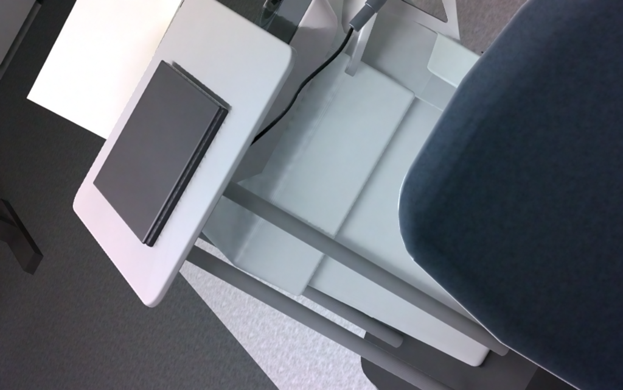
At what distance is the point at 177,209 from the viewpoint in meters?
2.49

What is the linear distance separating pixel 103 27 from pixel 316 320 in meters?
1.05

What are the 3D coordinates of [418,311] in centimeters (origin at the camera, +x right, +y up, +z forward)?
(17.0, -18.4, 272.7)

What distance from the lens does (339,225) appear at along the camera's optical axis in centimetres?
261.8

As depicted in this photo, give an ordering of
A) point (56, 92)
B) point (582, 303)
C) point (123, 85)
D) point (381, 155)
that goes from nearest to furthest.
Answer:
1. point (582, 303)
2. point (381, 155)
3. point (123, 85)
4. point (56, 92)

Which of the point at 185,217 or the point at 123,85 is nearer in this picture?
the point at 185,217

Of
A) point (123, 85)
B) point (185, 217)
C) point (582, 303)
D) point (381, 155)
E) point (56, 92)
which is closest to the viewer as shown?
point (582, 303)

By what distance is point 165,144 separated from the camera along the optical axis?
258.9 cm

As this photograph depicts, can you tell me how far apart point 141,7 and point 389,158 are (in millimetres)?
850

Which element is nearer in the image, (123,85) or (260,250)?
(260,250)

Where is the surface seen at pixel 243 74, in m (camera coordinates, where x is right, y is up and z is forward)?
(-0.099, 0.176, 2.505)

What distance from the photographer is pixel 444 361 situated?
290.3 centimetres

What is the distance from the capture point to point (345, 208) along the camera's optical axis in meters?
2.61

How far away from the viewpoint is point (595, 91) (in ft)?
4.70

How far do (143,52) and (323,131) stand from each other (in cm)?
71.0

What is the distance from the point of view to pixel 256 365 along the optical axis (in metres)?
3.89

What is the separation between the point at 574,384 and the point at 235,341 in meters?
2.52

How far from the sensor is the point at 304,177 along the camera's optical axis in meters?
2.58

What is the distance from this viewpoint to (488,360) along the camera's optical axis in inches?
110.12

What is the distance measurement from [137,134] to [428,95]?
0.47 meters

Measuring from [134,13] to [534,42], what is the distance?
1983 mm

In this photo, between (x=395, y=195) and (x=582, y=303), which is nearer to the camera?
(x=582, y=303)

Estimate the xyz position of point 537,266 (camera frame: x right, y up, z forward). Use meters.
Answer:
(0.197, -0.062, 1.502)
